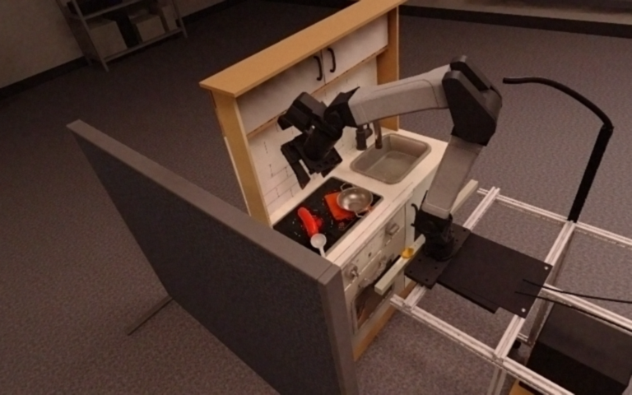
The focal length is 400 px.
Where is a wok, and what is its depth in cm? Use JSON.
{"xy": [364, 197], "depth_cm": 111.5}
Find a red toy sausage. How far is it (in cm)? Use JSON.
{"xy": [311, 227], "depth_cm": 103.4}
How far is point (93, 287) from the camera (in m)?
1.892
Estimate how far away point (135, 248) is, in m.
2.061
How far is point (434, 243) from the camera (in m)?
0.881
